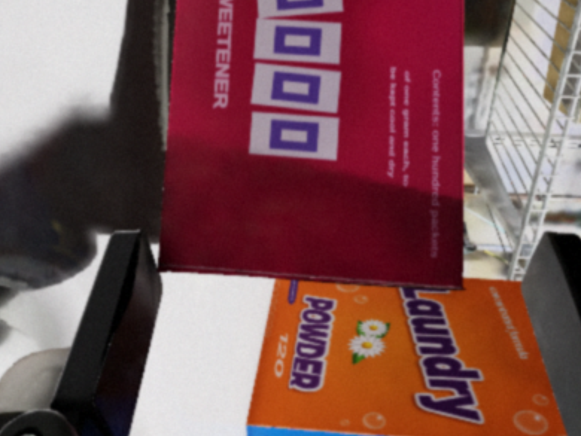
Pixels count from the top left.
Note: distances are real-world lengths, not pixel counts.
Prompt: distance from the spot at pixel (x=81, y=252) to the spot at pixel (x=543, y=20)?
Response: About 898 millimeters apart.

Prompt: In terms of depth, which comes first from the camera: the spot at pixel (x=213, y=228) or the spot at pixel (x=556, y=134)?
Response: The spot at pixel (x=213, y=228) is the nearer one.

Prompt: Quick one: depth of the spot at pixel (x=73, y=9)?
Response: Depth: 112 millimeters.

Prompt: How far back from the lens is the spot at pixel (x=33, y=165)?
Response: Estimated at 114 millimeters.

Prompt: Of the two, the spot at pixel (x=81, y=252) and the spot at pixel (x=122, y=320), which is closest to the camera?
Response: The spot at pixel (x=122, y=320), by the look of it.

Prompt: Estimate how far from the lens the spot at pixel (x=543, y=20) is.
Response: Approximately 837 millimeters.

